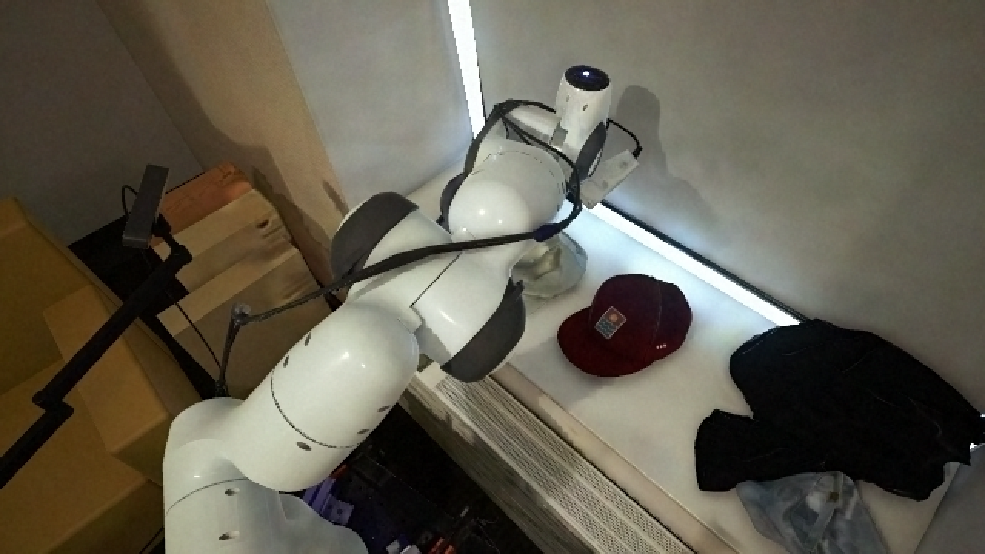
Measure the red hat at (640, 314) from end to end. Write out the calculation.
Physical size ≈ 26.1 cm
Edge pixels: (583, 370), (674, 283)
Apparent size = √((674 - 583)² + (370 - 283)²) = 126 px
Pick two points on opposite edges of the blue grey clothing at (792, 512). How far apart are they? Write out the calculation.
Physical size ≈ 19.8 cm
Edge pixels: (746, 512), (869, 512)
Apparent size = 869 - 746 = 123 px
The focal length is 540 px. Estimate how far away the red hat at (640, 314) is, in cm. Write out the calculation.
Depth = focal length · physical size / apparent size = 540 · 26.1 / 126 = 111.9 cm
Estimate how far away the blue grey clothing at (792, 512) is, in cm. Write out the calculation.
Depth = focal length · physical size / apparent size = 540 · 19.8 / 123 = 86.9 cm
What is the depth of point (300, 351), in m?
0.473
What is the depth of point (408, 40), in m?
1.183
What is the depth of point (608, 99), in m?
0.823
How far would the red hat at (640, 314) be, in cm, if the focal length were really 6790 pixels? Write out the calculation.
Depth = focal length · physical size / apparent size = 6790 · 26.1 / 126 = 1406.5 cm
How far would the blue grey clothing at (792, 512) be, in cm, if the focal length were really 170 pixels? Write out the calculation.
Depth = focal length · physical size / apparent size = 170 · 19.8 / 123 = 27.4 cm
